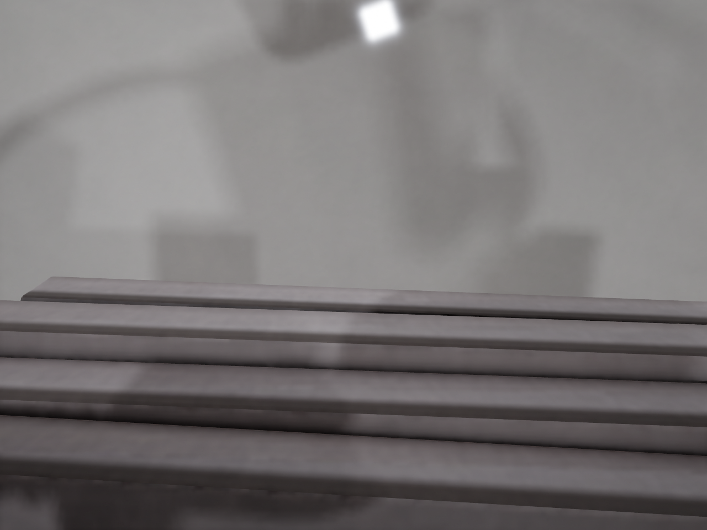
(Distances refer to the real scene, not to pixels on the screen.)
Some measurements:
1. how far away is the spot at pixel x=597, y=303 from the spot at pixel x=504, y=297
1.2 centimeters
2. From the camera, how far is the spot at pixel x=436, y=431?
5.5 centimeters
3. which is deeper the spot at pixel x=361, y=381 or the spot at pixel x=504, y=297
The spot at pixel x=504, y=297
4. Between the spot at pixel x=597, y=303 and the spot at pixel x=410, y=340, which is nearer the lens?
The spot at pixel x=410, y=340
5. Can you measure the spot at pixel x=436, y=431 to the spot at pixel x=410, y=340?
1.0 centimeters
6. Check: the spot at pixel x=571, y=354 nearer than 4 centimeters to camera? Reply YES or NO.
NO
